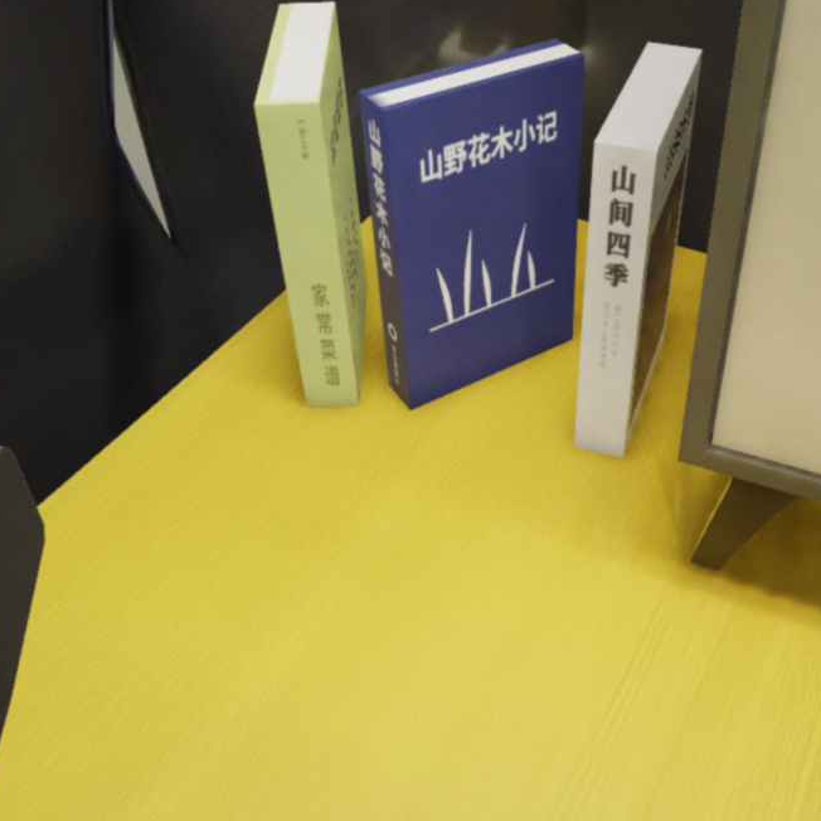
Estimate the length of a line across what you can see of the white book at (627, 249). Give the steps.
Actual span: about 29.2 cm
Edges: (600, 453), (655, 43)
Span in pixels = sqrt((655 - 600)^2 + (453 - 43)^2) = 414 px
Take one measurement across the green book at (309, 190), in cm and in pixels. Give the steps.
Actual span: about 29.8 cm
Edges: (289, 4), (334, 406)
Span in pixels = sqrt((334 - 289)^2 + (406 - 4)^2) = 405 px
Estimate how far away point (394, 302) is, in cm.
77.3
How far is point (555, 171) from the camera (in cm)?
77.8
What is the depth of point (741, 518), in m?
0.668
